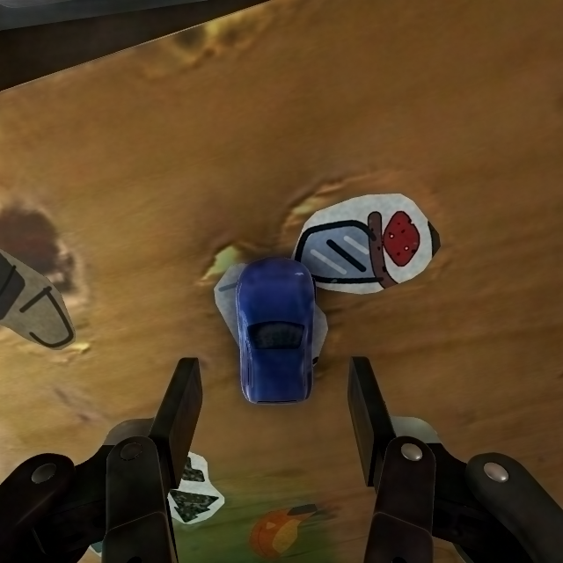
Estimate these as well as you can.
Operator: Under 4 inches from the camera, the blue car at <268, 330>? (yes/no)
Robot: No
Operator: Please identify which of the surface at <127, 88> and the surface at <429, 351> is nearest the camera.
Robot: The surface at <127, 88>
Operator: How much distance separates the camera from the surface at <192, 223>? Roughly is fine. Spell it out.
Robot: Six inches
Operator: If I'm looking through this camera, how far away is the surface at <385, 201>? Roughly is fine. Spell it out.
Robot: Six inches
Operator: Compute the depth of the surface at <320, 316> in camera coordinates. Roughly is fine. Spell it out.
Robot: Six inches
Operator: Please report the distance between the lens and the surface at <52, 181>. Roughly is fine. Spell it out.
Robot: Five inches
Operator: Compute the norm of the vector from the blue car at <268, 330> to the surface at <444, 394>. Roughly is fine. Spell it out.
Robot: Four inches
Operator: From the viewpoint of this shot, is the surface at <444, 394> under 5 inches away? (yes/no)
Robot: No
